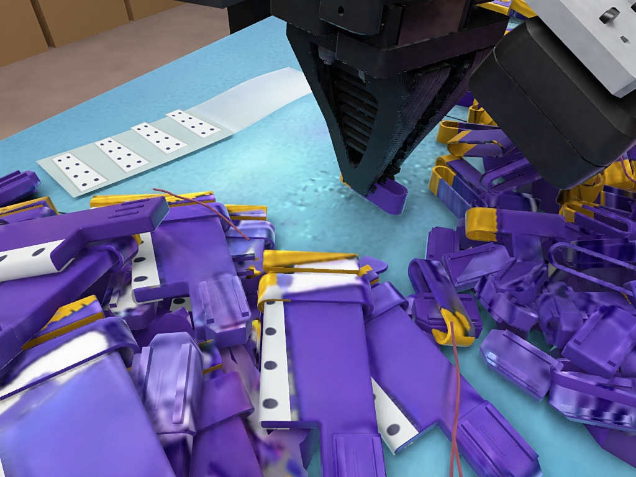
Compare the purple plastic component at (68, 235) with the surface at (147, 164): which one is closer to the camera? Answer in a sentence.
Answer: Looking at the purple plastic component at (68, 235) and the surface at (147, 164), the camera sits closer to the purple plastic component at (68, 235).
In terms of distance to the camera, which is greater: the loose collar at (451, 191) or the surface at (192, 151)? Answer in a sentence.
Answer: Of the loose collar at (451, 191) and the surface at (192, 151), the one sitting further away is the surface at (192, 151).
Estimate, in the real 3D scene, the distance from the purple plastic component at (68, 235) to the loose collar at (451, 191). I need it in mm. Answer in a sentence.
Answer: Taking depth into account, the purple plastic component at (68, 235) and the loose collar at (451, 191) are 165 millimeters apart.
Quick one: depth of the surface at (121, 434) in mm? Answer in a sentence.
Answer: In camera coordinates, the surface at (121, 434) has a depth of 88 millimeters.
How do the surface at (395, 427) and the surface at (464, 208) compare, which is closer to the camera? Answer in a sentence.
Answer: Of the surface at (464, 208) and the surface at (395, 427), the one nearer the lens is the surface at (395, 427).
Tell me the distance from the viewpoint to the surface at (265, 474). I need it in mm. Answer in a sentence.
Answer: Looking through the camera, the surface at (265, 474) is about 116 millimeters away.
